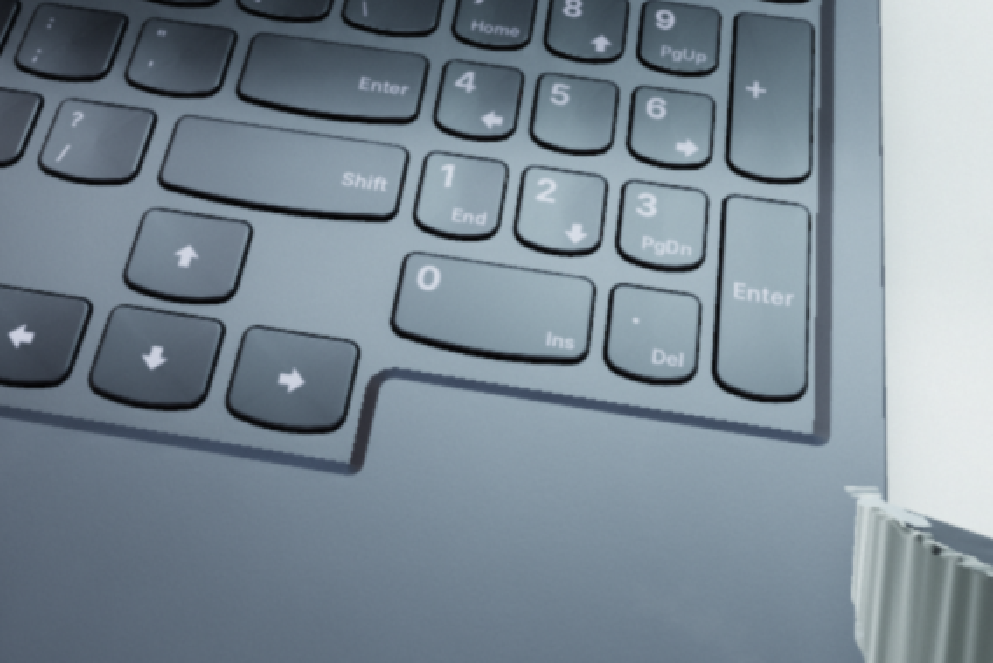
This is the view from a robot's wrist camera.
To point the jaws dead-on at pixel [112, 16], how much should they move horizontally and vertically in the end effector's frame?
1: left 52 millimetres and up 48 millimetres
2: right 52 millimetres and down 48 millimetres
3: left 52 millimetres and down 48 millimetres
4: right 52 millimetres and up 48 millimetres
1
how far is pixel [112, 16] in front of gripper along the direction its pointing
1: 70 millimetres
2: 104 millimetres
3: 48 millimetres
4: 153 millimetres
2
